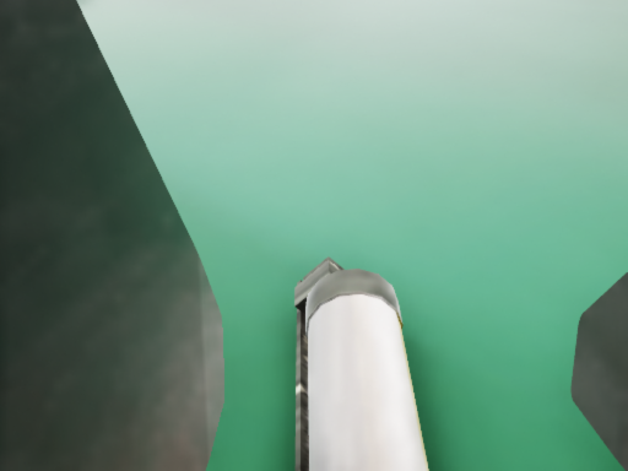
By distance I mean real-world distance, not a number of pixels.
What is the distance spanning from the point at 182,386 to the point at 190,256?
0.012 m

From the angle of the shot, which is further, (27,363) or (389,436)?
(389,436)

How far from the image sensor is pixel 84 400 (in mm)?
38

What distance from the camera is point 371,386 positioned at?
94mm

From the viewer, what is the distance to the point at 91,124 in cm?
3.9

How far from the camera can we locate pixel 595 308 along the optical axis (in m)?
0.078

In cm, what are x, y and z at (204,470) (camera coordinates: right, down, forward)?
(-1.2, 2.5, 7.0)

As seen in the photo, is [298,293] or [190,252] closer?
[190,252]

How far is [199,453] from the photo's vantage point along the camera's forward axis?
6.8 centimetres

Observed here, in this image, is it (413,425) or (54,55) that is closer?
(54,55)

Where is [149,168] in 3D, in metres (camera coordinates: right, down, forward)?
(-0.012, -0.005, 0.050)

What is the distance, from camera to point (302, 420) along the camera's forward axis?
10.3 cm

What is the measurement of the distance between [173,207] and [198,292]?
0.013 metres

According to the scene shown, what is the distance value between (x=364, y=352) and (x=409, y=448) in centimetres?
1.7

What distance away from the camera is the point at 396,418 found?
0.298 feet

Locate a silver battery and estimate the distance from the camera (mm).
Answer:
(364, 405), 92 mm

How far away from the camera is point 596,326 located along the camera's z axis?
7.8 centimetres

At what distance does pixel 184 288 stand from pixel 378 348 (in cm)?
4.8
